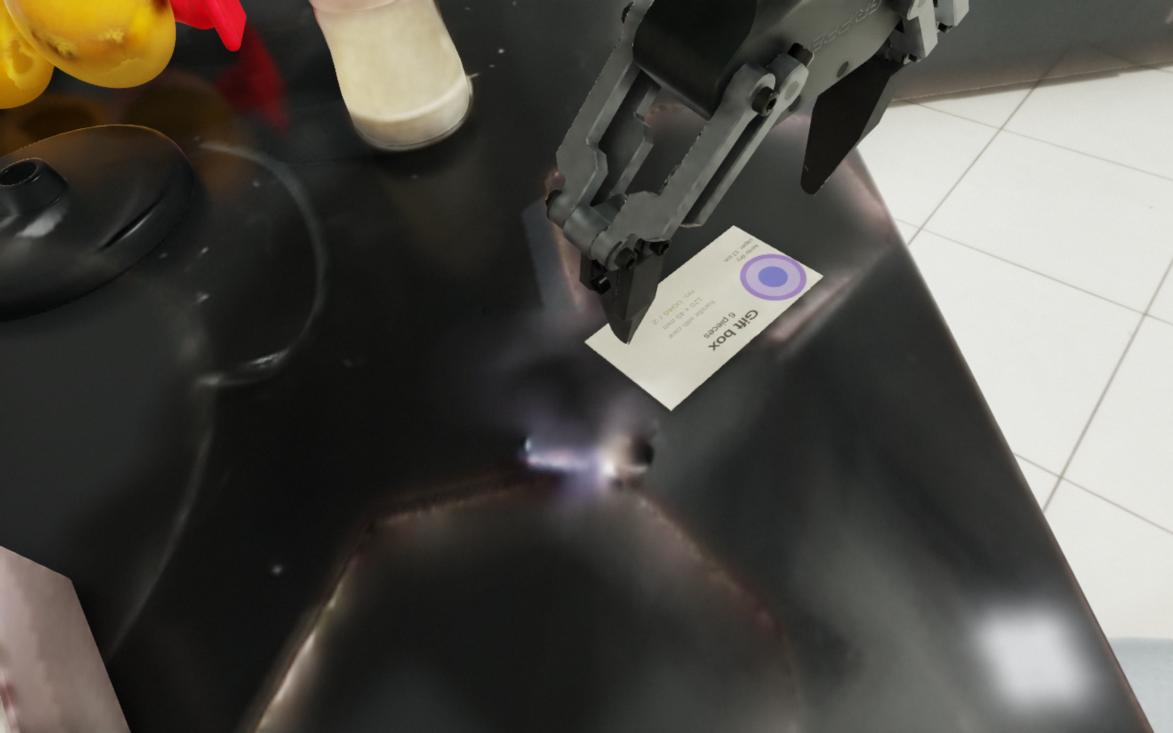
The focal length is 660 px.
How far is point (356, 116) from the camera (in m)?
0.362
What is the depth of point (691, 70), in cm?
13.8
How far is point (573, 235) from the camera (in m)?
0.162
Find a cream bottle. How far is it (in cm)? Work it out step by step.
Pixel: (389, 98)
Edge pixels: (377, 7), (423, 140)
Size in the image = sqrt((423 - 377)^2 + (140 - 7)^2) = 141 px
True size: about 6.9 cm
Depth = focal length * true size / size in the image = 660 * 6.9 / 141 = 32.3 cm
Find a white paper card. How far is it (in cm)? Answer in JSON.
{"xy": [733, 301], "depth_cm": 27.4}
